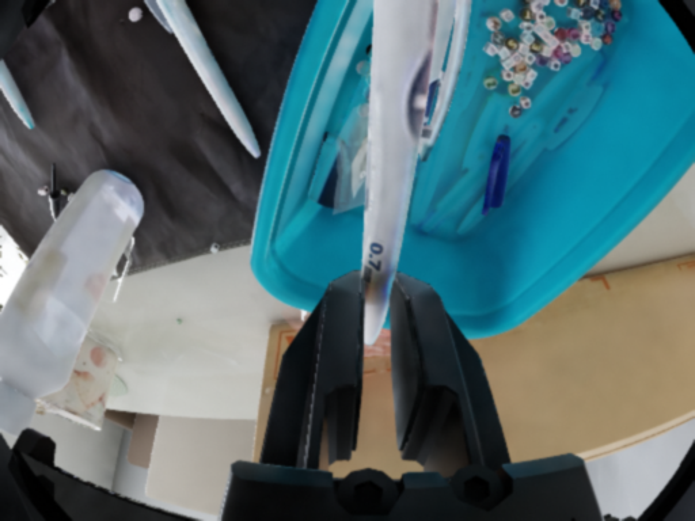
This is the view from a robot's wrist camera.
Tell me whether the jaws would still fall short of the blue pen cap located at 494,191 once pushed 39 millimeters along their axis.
Yep.

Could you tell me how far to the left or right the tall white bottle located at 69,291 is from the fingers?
145 millimeters to the left.

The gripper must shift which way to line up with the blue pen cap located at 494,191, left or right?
Right.

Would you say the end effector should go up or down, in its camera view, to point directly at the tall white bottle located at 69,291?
Down.

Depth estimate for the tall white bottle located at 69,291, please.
130 millimeters.

